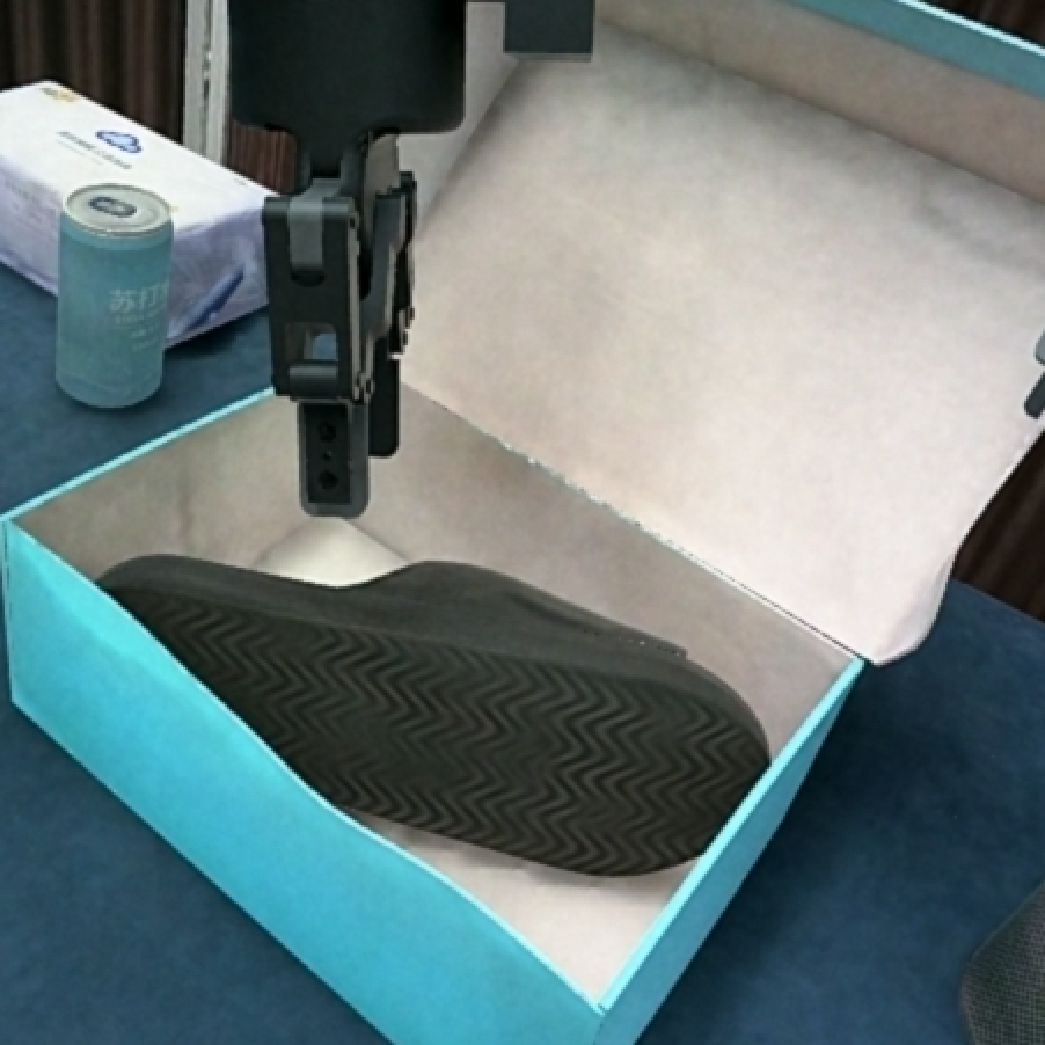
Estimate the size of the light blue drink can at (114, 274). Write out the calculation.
True size: about 12.2 cm
Edge pixels: (112, 407), (116, 183)
Apparent size = sqrt((116 - 112)^2 + (407 - 183)^2) = 224 px
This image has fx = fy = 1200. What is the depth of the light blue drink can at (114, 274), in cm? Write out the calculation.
Depth = focal length * true size / apparent size = 1200 * 12.2 / 224 = 65.4 cm
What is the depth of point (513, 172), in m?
0.579
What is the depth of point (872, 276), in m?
0.517
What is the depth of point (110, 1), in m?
1.155
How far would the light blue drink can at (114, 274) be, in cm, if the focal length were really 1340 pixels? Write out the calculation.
Depth = focal length * true size / apparent size = 1340 * 12.2 / 224 = 73.0 cm
